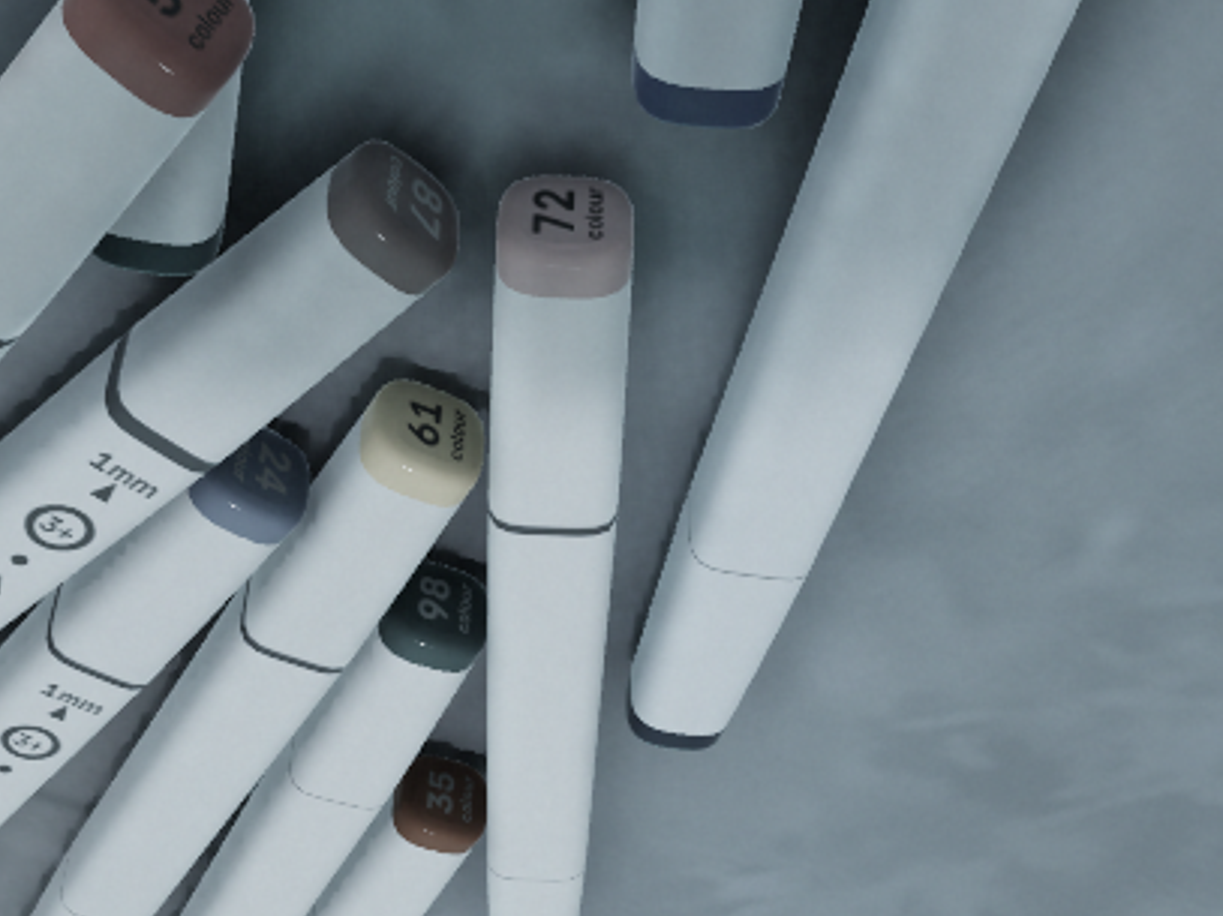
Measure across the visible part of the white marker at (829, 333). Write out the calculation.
Physical size ≈ 1.7 cm
Edges: (757, 301), (906, 369)
Apparent size = √((906 − 757)² + (369 − 301)²) = 164 px
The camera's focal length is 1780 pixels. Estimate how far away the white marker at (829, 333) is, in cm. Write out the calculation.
Distance from the camera = focal length × physical size ÷ apparent size = 1780 × 1.7 ÷ 164 = 18.5 cm
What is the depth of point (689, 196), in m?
0.175
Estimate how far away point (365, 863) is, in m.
0.255
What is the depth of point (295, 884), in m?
0.255
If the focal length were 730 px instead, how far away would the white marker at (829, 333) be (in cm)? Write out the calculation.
Distance from the camera = focal length × physical size ÷ apparent size = 730 × 1.7 ÷ 164 = 7.6 cm
